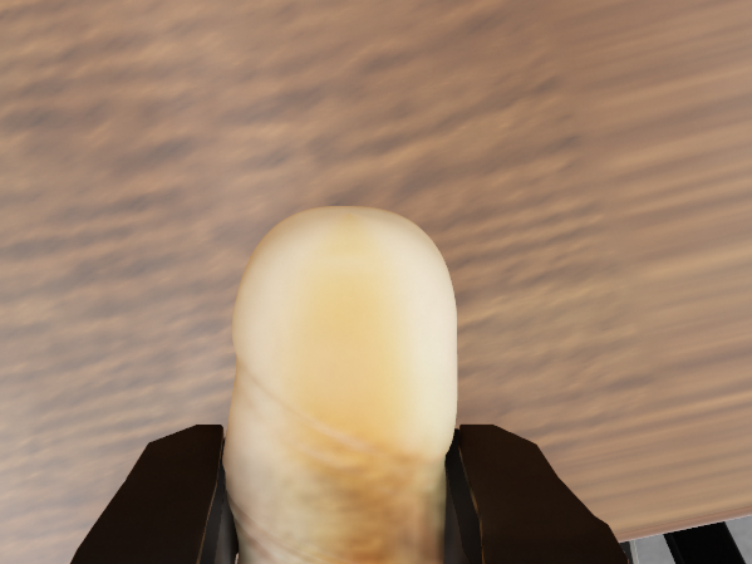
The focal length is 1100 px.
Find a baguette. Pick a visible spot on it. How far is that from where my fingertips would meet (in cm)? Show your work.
Where the fingertips would meet: pixel (336, 486), depth ~ 17.0 cm
Baguette: pixel (358, 284), depth ~ 13.9 cm
Ahead = object depth - fingertip depth = 13.9 - 17.0 = -3.1 cm
Right of the fingertips ~ 0.2 cm
Down from the fingertips ~ -3.1 cm
Total distance = sqrt(ahead**2 + right**2 + down**2) = sqrt((-3.1)**2 + 0.2**2 + (-3.1)**2) = 4.4 cm
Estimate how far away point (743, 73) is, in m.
0.19
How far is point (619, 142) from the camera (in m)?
0.20
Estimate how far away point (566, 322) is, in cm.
21.2
